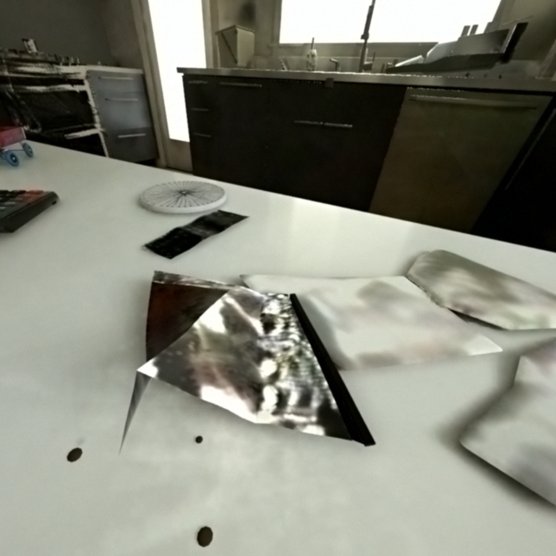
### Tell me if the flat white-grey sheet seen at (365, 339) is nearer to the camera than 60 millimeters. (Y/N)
N

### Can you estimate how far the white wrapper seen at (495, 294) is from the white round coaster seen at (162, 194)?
about 336 millimeters

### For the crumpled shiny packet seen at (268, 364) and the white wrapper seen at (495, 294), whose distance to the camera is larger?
the white wrapper

